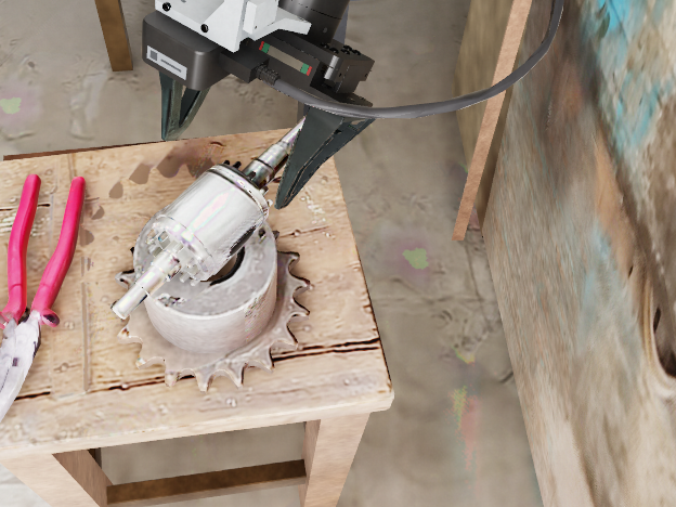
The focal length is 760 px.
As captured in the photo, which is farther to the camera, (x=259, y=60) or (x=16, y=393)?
(x=16, y=393)

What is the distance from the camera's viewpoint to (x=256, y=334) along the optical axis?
55.9cm

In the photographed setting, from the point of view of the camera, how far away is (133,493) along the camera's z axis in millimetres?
789

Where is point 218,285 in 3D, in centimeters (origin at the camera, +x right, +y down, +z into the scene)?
(-8.2, 2.2, 51.2)

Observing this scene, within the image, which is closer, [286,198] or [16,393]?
[286,198]

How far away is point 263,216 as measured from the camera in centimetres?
50.7

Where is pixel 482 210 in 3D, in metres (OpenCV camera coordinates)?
(0.217, -0.065, 1.166)

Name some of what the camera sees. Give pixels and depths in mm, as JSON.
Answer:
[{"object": "red handled pliers", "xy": [16, 336], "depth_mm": 543}, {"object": "silver motor rotor", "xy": [205, 223], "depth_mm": 475}]

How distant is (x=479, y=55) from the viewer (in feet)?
3.74

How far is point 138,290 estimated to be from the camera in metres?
0.47

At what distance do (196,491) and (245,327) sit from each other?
339 mm

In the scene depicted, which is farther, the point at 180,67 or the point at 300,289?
the point at 300,289

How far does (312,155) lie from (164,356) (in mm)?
209

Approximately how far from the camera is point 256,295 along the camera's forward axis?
510mm

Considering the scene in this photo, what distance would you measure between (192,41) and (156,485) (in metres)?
0.57

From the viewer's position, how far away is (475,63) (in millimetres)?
1168

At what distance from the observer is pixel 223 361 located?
0.55 metres

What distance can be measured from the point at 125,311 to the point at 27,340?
0.410 ft
